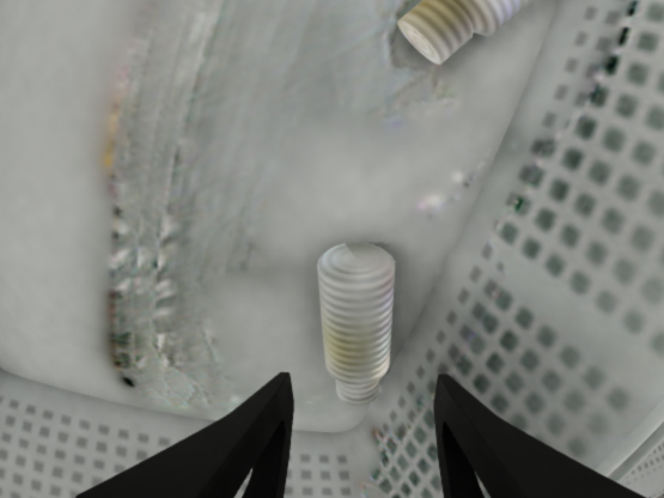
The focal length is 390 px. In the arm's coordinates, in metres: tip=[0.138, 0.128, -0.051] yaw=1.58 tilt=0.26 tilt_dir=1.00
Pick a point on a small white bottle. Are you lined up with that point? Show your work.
Small white bottle: at (363, 315)
Going straight down, the gripper lands at: (345, 322)
Gap right in the picture ≈ 0.006 m
Gap up in the picture ≈ 0.004 m
Picture right, in the arm's axes = (cos(yaw), sin(yaw)) = (cos(1.58), sin(1.58)) = (-0.009, 1.000)
Picture up, in the arm's axes = (-sin(yaw), cos(yaw)) = (-1.000, -0.009)
Move = gap right × picture right + gap up × picture up = 0.006 × (-0.009, 1.000) + 0.004 × (-1.000, -0.009) = (-0.004, 0.006) m
Goal = tip + move = (0.138, 0.128) + (-0.004, 0.006) = (0.134, 0.134) m
Distance to move = √((-0.004)² + 0.006²) = 0.007 m
Lined up (within 0.02 m)? 0.007 < 0.02, so yes
